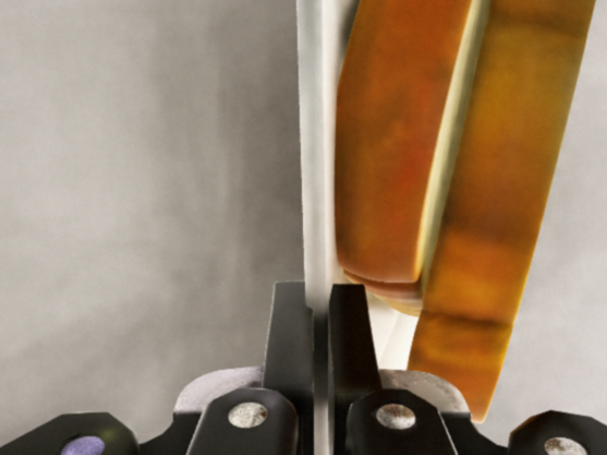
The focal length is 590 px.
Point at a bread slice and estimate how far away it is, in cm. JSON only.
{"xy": [500, 122], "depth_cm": 12.3}
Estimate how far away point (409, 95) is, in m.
0.104
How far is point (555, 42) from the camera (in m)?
0.119
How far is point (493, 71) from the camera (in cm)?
12.2
